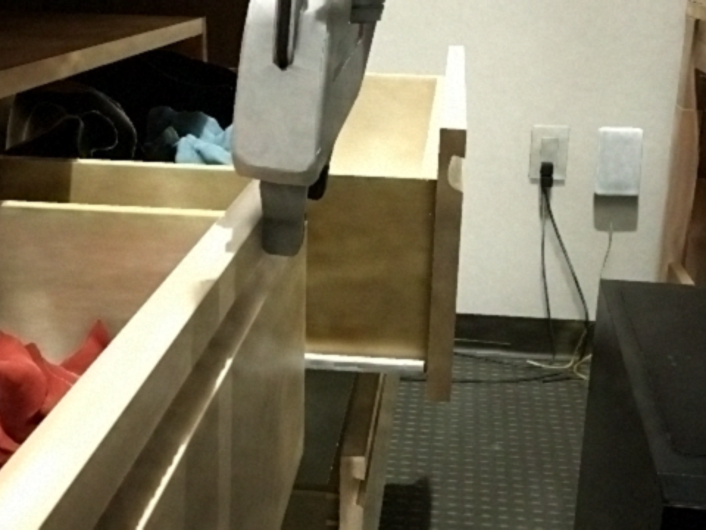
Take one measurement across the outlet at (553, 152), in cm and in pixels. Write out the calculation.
Real span: about 7.4 cm
Opposite edges: (531, 151), (567, 153)
Span in pixels = sqrt((567 - 531)^2 + (153 - 151)^2) = 36 px
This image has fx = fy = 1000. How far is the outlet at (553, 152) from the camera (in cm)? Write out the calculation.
Distance = focal length * real span / span in pixels = 1000 * 7.4 / 36 = 205.6 cm
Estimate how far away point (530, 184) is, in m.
2.072
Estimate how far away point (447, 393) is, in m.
0.734
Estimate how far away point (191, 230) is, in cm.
60.4
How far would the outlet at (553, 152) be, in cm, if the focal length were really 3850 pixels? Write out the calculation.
Distance = focal length * real span / span in pixels = 3850 * 7.4 / 36 = 791.4 cm
